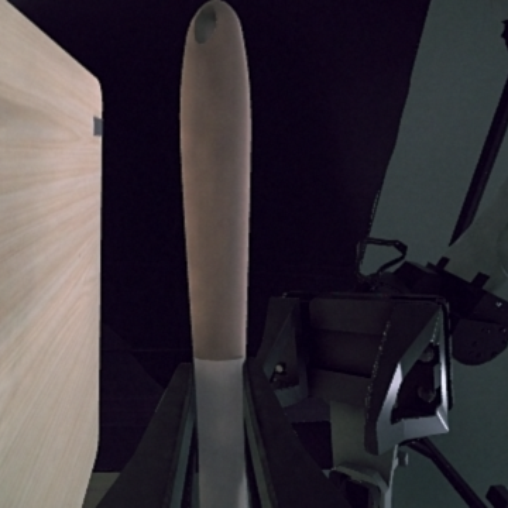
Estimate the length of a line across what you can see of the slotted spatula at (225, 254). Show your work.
True size ≈ 1.8 cm
Edge pixels: (188, 254), (248, 254)
Size in the image = 248 − 188 = 60 px
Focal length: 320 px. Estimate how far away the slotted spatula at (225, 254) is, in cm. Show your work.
Depth = focal length × true size ÷ size in the image = 320 × 1.8 ÷ 60 = 9.6 cm
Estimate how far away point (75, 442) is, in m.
0.416
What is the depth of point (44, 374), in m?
0.288
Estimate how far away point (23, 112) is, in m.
0.212
